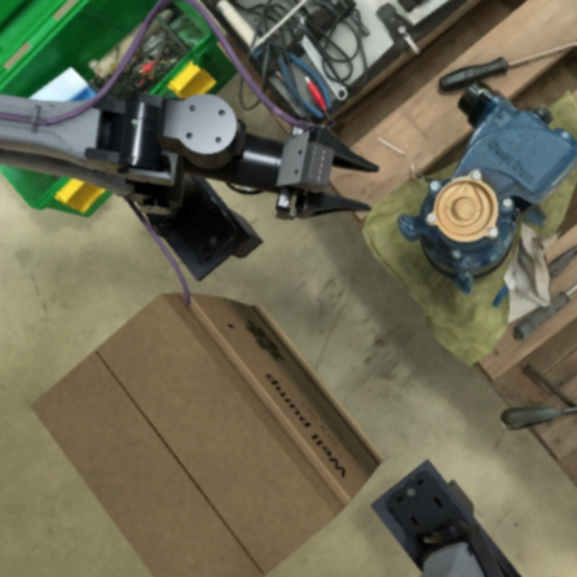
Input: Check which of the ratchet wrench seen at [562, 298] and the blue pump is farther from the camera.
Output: The ratchet wrench
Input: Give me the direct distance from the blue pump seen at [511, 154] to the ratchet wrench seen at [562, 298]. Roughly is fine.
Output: 0.24 m
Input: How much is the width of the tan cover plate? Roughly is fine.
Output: 0.07 m
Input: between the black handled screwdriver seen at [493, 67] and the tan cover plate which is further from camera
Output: The black handled screwdriver
